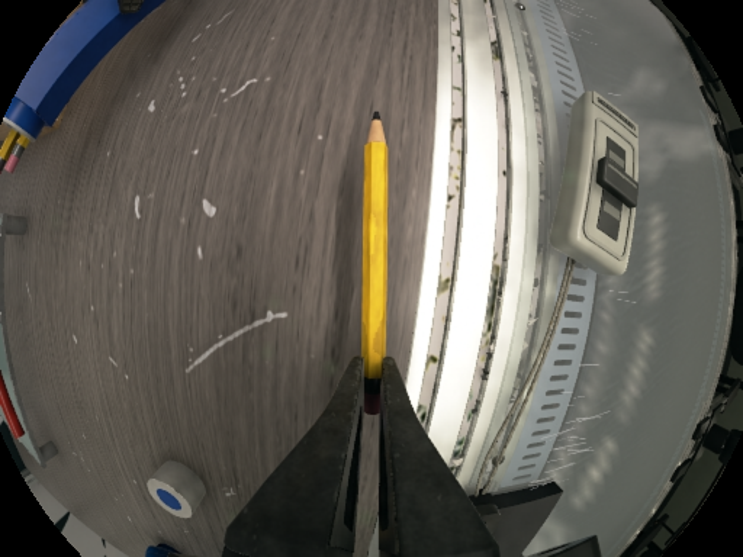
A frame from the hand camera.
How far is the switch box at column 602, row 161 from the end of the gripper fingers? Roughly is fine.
16 cm.
